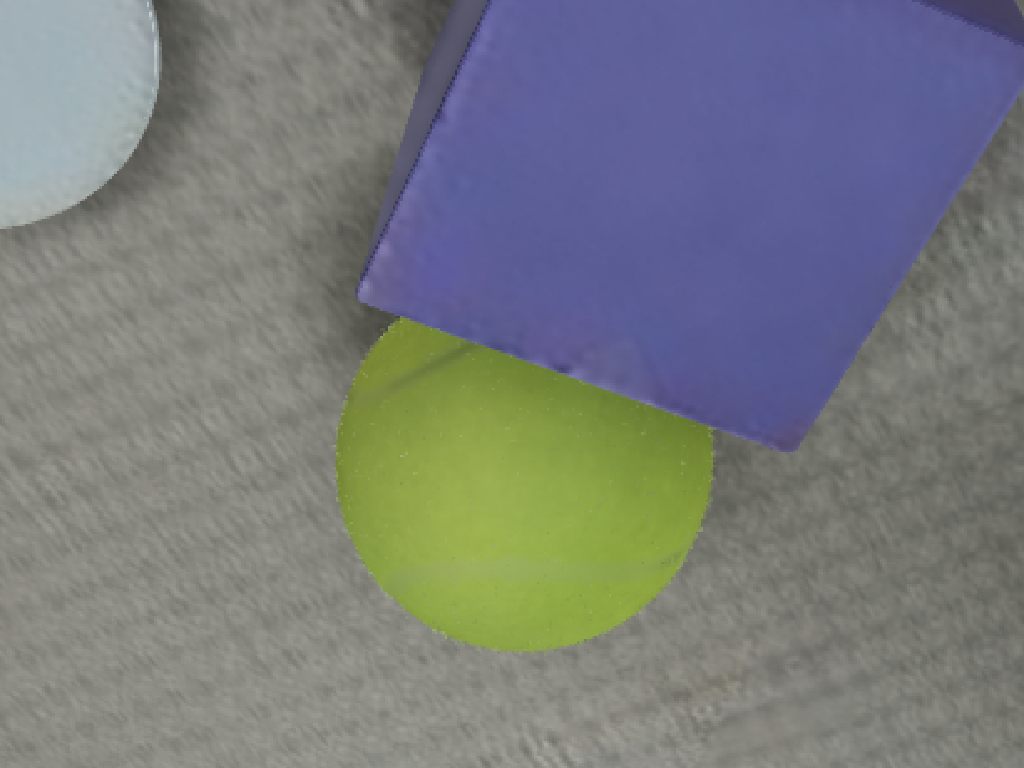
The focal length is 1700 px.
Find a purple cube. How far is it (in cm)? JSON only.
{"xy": [794, 3], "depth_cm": 21.3}
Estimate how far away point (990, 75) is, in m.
0.218
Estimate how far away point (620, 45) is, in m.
0.217
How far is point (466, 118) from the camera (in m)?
0.223
